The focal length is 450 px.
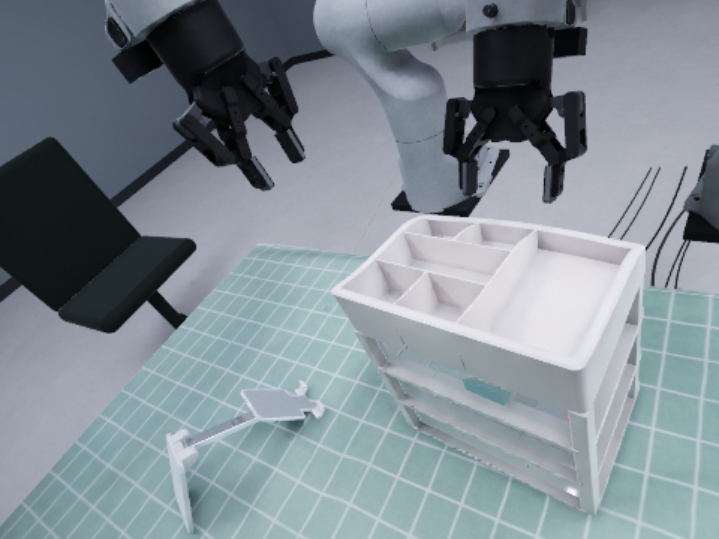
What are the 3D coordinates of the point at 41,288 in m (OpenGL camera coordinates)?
(-1.097, -0.066, -1.629)

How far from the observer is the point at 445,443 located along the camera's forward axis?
0.51 m

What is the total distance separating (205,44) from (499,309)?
1.131ft

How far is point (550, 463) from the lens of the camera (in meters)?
0.39

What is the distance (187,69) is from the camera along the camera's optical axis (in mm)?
412

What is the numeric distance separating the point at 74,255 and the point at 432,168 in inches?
58.64

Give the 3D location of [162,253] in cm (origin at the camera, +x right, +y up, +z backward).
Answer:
(-72.0, 5.7, -170.4)

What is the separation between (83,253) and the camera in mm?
1727

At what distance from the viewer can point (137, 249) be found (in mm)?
1816

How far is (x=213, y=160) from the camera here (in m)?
0.46

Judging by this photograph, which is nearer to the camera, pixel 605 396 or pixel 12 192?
pixel 605 396

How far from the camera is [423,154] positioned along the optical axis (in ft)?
2.52

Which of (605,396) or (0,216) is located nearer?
(605,396)

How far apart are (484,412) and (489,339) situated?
0.381 feet

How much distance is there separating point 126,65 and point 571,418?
1.630 ft

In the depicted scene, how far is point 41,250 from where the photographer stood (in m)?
1.62

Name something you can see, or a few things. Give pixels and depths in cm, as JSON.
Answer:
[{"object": "white drawer organizer", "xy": [490, 363], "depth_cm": 31.3}, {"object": "office chair", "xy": [30, 231], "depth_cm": 159.1}]

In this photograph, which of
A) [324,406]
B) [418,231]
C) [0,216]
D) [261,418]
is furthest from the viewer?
[0,216]
